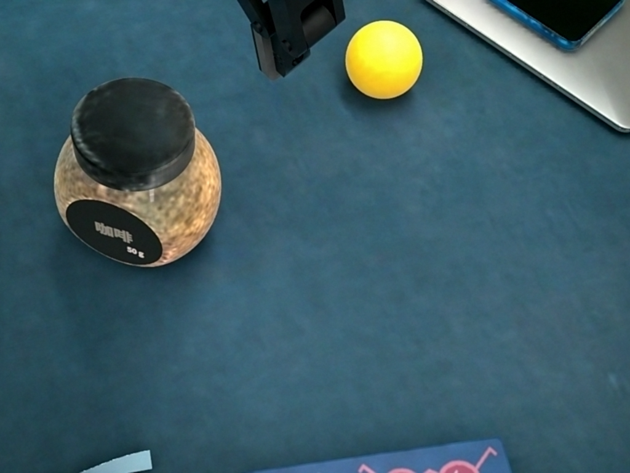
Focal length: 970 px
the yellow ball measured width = 50 mm
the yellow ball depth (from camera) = 618 mm
